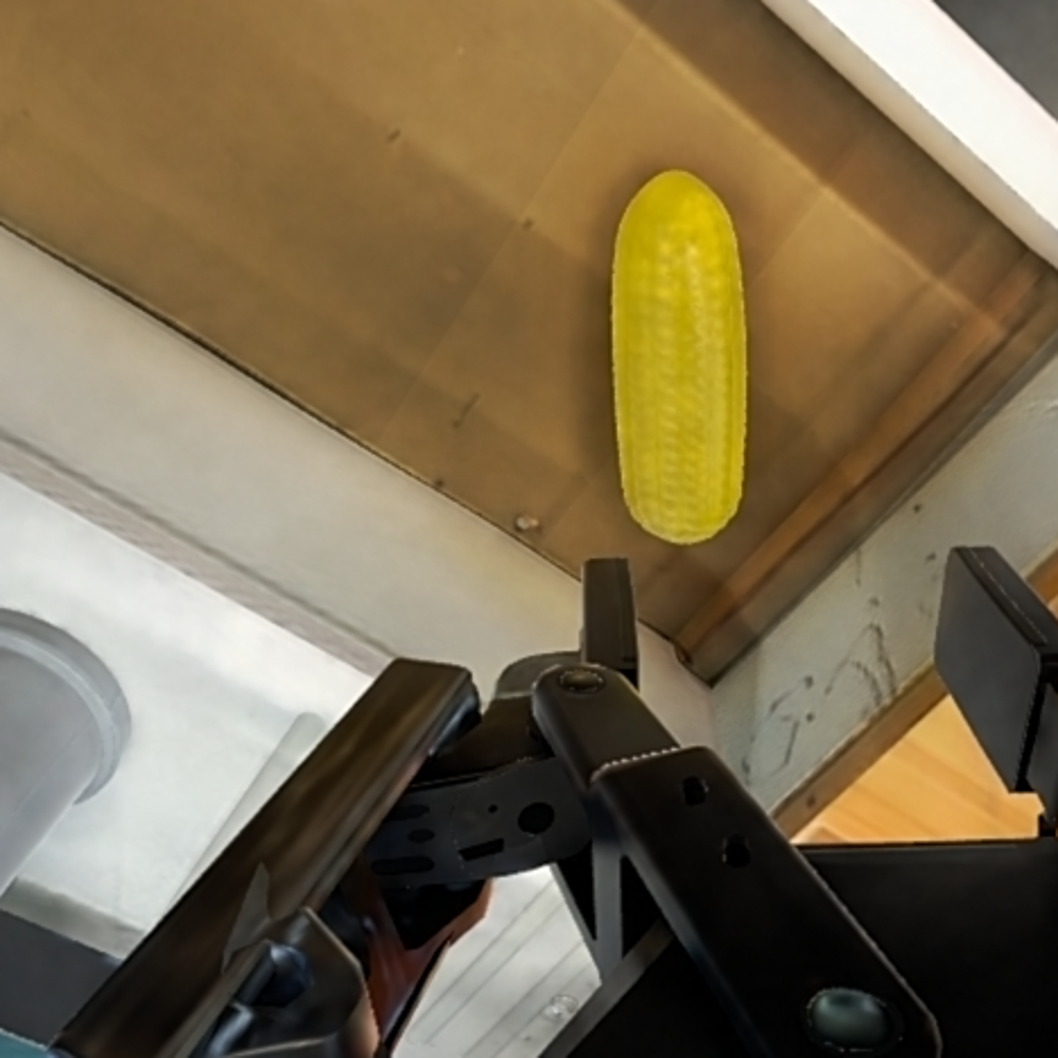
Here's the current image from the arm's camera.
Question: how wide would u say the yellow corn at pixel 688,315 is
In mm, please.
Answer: 33 millimeters

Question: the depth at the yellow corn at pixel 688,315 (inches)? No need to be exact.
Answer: 10 inches

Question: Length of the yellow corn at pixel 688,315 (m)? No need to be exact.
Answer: 0.09 meters

